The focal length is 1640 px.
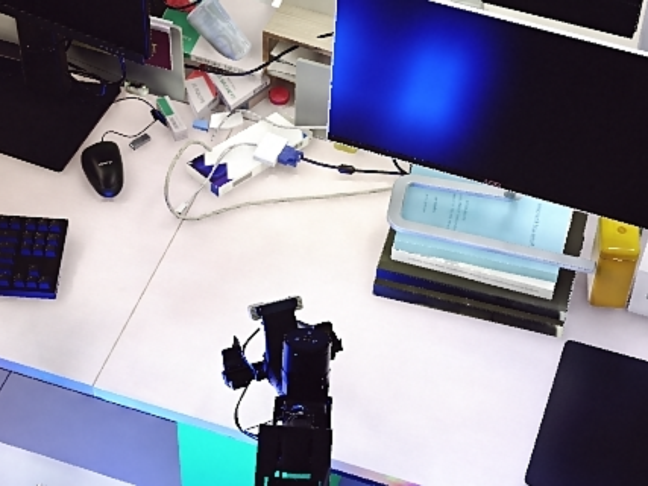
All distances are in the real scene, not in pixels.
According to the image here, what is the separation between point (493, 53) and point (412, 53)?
12.0 cm

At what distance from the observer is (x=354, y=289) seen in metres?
2.493

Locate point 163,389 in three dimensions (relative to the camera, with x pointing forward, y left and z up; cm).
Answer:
(236.2, 23.2, -21.1)

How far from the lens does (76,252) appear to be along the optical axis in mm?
2527

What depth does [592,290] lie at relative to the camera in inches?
96.86

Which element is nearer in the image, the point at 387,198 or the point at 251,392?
the point at 251,392

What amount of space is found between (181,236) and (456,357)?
1.559ft

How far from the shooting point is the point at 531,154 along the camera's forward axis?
2.325 m

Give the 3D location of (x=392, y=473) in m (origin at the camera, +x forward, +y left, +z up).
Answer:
(2.278, -0.095, -0.320)

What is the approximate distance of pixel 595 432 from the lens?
2327 mm

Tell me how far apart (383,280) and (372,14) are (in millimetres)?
432

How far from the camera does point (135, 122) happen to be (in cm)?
271.5

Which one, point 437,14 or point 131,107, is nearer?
point 437,14

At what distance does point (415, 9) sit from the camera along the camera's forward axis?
7.280ft

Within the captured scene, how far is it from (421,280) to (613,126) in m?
0.394

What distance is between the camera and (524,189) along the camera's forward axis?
2376 mm

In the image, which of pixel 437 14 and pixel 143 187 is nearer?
pixel 437 14
